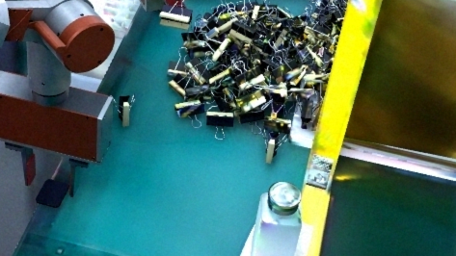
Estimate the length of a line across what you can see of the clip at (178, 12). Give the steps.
True size: about 4.3 cm
Edge pixels: (162, 9), (191, 16)
Apparent size = sqrt((191 - 162)^2 + (16 - 9)^2) = 30 px
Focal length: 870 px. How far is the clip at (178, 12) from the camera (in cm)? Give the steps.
Depth = focal length * true size / apparent size = 870 * 4.3 / 30 = 124.7 cm
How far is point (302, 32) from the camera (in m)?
1.462
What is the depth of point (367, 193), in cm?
126.8
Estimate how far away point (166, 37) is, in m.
1.500
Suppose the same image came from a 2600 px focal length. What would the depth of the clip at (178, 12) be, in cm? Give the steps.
Depth = focal length * true size / apparent size = 2600 * 4.3 / 30 = 372.7 cm
